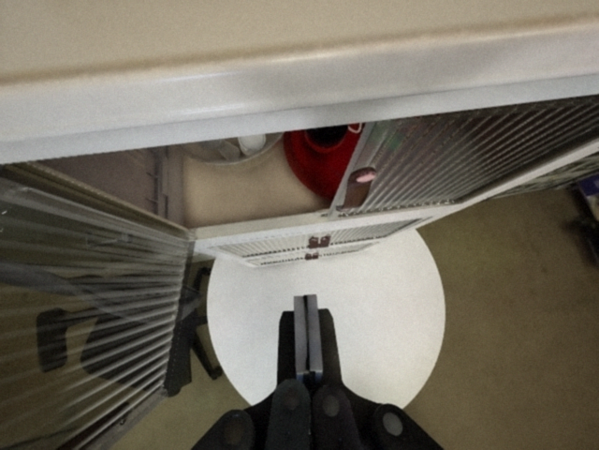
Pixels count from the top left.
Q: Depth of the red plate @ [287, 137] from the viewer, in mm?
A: In camera coordinates, the red plate @ [287, 137] has a depth of 366 mm.
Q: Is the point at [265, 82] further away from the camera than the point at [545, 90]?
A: no
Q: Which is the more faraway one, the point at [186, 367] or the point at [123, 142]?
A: Looking at the point at [186, 367] and the point at [123, 142], the one further back is the point at [186, 367].
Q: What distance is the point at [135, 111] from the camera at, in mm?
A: In this image, the depth of the point at [135, 111] is roughly 80 mm.
